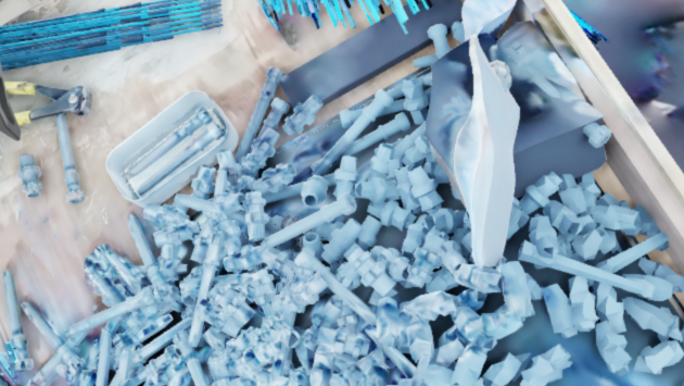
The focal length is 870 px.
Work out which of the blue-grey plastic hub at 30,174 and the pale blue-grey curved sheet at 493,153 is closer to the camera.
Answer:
The pale blue-grey curved sheet.
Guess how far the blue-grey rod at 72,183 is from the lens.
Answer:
Approx. 0.858 metres.
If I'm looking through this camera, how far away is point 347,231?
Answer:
Approx. 0.746 metres.
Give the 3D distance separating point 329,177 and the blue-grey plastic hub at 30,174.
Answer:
Approx. 0.301 metres.
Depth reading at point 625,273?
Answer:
Approx. 0.721 metres.
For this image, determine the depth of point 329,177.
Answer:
Approx. 0.806 metres.
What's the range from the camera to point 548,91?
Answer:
Approx. 0.719 metres.
